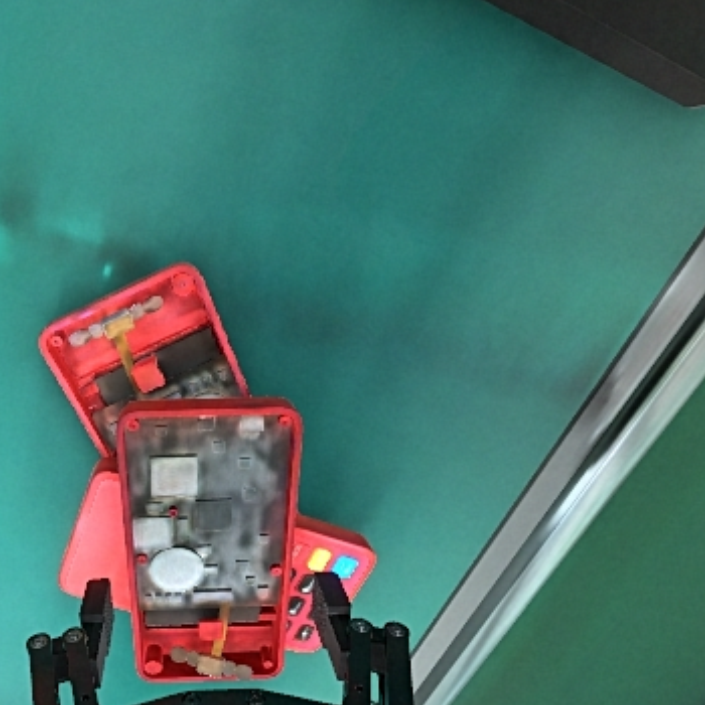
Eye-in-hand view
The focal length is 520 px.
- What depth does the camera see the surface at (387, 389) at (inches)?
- ~9.0 in
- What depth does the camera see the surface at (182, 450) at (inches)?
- ~6.5 in
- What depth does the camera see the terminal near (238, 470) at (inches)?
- ~6.8 in
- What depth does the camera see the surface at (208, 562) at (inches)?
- ~7.0 in
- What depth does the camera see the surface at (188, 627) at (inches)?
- ~7.4 in
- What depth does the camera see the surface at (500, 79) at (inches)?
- ~8.3 in
